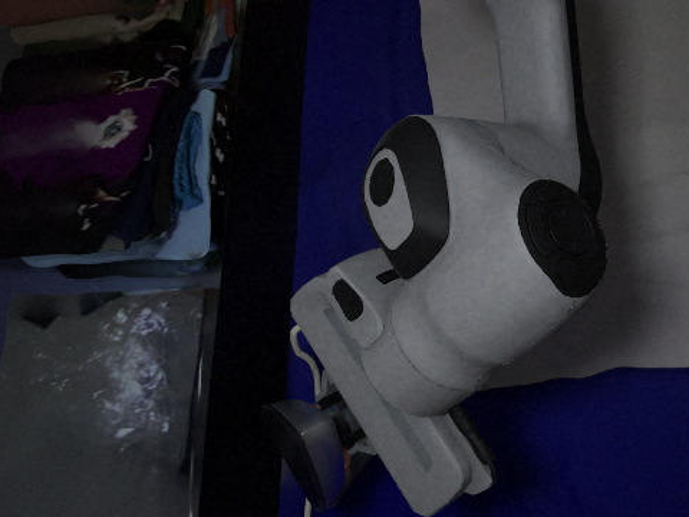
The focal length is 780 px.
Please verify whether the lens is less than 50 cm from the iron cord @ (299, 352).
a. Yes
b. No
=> b
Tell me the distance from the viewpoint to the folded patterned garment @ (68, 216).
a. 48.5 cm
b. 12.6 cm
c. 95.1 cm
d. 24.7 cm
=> c
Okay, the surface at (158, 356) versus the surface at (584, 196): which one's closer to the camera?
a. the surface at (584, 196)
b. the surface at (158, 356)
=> a
